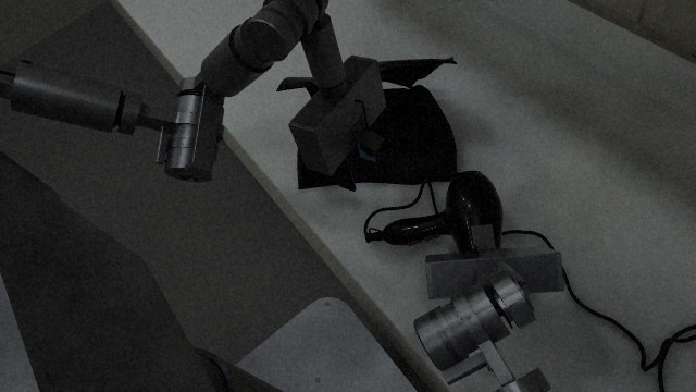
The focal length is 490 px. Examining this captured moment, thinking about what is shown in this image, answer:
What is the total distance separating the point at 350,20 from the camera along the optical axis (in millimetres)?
1169

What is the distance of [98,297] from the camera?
428 millimetres

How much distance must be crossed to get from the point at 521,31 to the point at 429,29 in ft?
0.641

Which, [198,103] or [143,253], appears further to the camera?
[143,253]

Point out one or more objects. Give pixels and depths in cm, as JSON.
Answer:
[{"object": "black hair dryer power cord", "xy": [661, 353], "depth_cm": 63.8}]

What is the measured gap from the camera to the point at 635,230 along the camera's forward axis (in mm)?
782

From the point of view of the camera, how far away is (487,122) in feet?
3.093

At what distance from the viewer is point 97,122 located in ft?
2.079

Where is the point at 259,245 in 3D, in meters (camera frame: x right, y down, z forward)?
(-0.351, 0.196, 1.959)

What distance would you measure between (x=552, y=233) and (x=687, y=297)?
0.201 m

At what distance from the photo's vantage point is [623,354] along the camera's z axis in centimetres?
69.7

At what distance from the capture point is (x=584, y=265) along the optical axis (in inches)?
30.33

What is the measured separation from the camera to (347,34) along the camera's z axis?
1147mm

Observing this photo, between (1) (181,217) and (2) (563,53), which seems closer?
(2) (563,53)

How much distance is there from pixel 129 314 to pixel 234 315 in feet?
4.644

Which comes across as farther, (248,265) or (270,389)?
(248,265)

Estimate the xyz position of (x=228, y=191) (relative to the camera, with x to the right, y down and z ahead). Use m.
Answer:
(-0.512, -0.021, 2.127)

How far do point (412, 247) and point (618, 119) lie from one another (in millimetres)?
441
